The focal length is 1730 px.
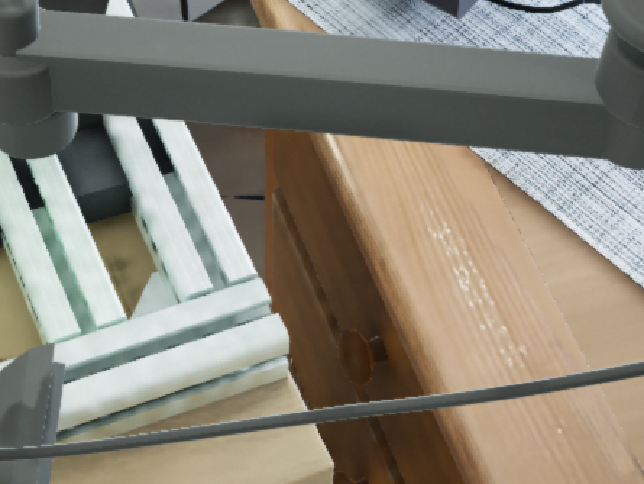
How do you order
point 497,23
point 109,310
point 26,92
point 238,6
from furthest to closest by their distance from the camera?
point 238,6, point 497,23, point 109,310, point 26,92

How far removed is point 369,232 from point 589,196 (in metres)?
0.134

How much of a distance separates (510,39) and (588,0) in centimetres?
5.7

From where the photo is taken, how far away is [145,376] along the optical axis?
0.800 meters

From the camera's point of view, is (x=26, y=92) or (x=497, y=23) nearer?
(x=26, y=92)

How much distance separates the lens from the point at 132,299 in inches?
34.24

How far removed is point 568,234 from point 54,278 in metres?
0.337

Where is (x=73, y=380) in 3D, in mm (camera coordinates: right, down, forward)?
(-117, 65, 811)

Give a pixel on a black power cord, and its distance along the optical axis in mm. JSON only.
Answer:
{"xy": [579, 0], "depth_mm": 1082}

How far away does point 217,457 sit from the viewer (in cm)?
81.9

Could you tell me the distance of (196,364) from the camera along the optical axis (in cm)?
80.5

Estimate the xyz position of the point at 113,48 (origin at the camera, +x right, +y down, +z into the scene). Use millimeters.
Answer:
(-60, -55, 495)

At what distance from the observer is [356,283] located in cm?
121.3

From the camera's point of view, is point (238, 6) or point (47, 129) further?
point (238, 6)

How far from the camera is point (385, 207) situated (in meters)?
1.031

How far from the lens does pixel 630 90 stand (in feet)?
1.580

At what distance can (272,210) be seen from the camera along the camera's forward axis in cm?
143.6

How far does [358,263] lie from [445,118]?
0.694 meters
